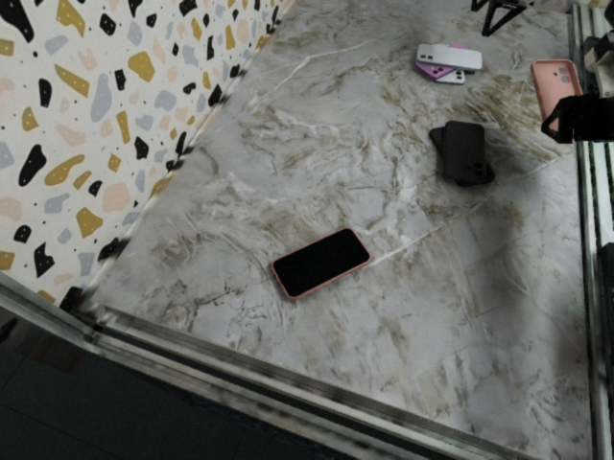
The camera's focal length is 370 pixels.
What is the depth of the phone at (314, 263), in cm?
60.7
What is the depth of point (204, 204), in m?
0.663
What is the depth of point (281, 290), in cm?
57.4
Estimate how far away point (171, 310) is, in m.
0.558
